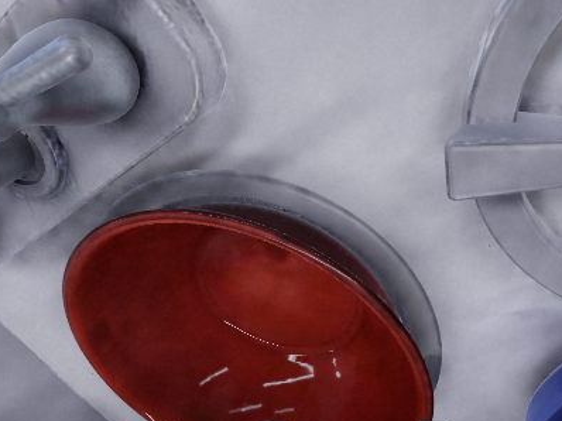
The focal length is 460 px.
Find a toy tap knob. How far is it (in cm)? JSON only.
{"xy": [91, 68], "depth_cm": 11.8}
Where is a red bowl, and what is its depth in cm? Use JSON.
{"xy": [184, 288], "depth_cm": 23.8}
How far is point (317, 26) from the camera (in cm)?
13.6
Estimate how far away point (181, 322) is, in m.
0.244
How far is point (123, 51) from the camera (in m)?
0.128
